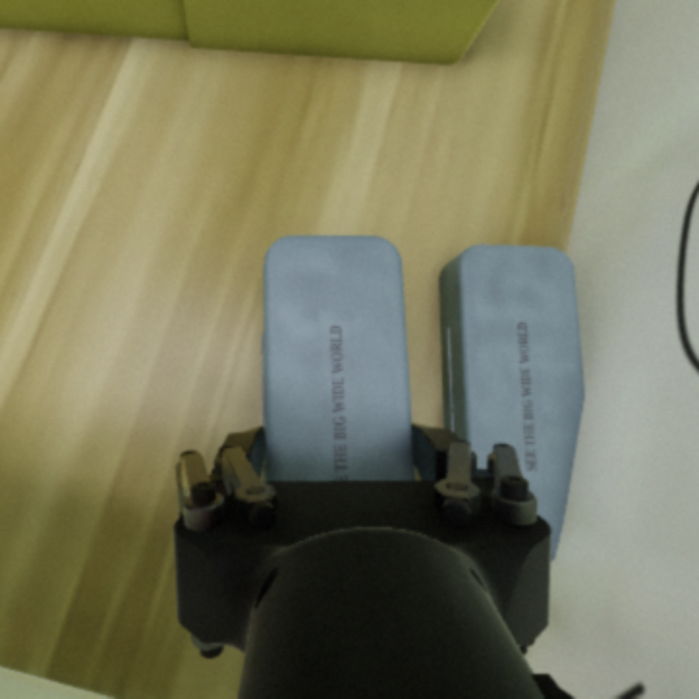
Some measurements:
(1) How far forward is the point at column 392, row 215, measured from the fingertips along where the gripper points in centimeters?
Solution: 6.6 cm.
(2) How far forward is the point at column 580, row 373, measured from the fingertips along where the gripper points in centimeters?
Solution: 1.9 cm.
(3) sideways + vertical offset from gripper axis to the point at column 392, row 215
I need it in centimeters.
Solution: Right: 3.9 cm, then up: 11.6 cm.
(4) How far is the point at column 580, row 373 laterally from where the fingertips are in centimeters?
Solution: Right: 13.1 cm.
